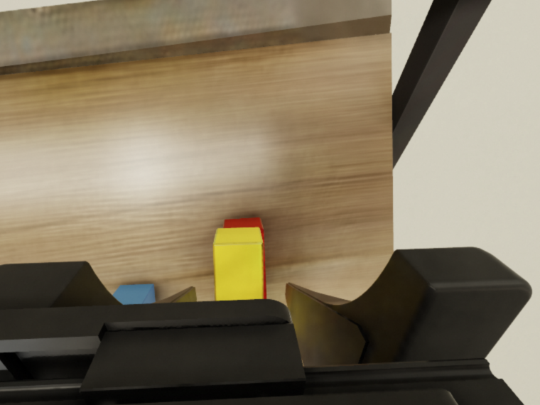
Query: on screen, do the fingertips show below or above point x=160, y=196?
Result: below
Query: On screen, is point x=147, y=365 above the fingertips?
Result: no
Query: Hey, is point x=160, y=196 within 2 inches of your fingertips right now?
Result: no
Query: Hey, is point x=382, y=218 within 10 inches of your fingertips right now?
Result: yes
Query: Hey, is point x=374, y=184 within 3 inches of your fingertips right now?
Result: no
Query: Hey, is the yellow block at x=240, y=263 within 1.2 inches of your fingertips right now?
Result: yes
